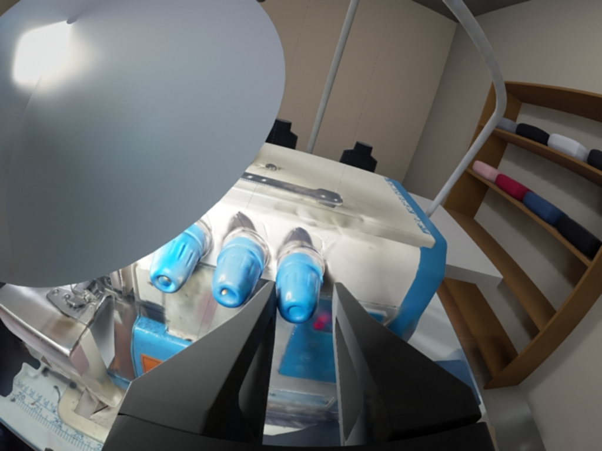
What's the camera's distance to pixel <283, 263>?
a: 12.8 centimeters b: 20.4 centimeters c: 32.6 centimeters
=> a: 12.8 centimeters
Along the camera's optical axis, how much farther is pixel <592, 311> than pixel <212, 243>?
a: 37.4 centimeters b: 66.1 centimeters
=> b: 66.1 centimeters
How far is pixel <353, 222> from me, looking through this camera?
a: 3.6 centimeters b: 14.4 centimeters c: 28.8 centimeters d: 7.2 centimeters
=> b: 14.4 centimeters
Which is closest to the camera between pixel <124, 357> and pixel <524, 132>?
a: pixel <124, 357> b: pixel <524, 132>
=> a: pixel <124, 357>
